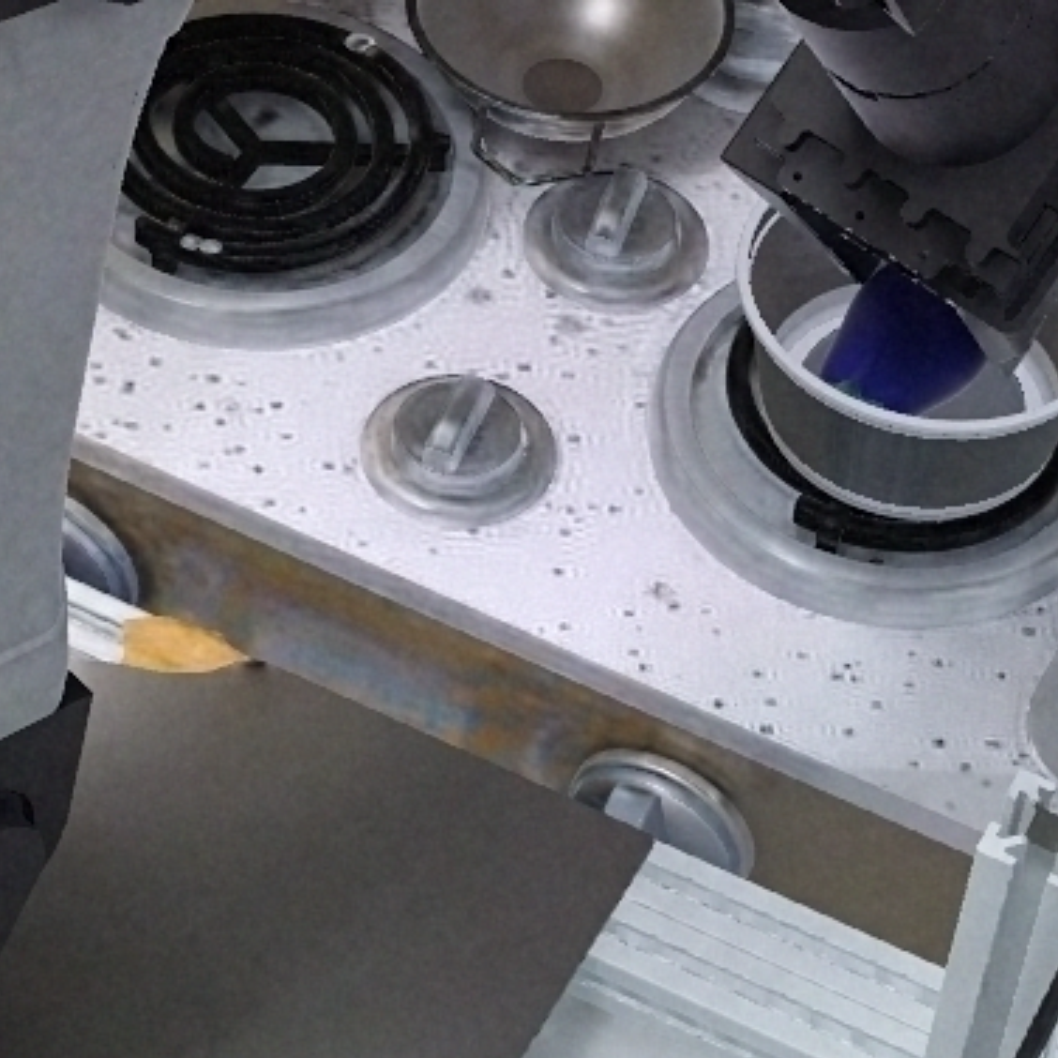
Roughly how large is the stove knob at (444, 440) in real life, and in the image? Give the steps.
Physical size ≈ 3.6 cm
Endpoints: (394, 454), (520, 420)
Size in the image = sqrt((520 - 394)^2 + (454 - 420)^2) = 131 px
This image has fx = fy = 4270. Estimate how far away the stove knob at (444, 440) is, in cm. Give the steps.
Distance from the camera = focal length * physical size / size in the image = 4270 * 3.6 / 131 = 117.3 cm
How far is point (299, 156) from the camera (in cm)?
124.0
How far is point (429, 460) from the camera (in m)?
1.164
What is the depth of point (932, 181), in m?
1.073
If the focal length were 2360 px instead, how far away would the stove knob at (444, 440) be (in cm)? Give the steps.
Distance from the camera = focal length * physical size / size in the image = 2360 * 3.6 / 131 = 64.9 cm
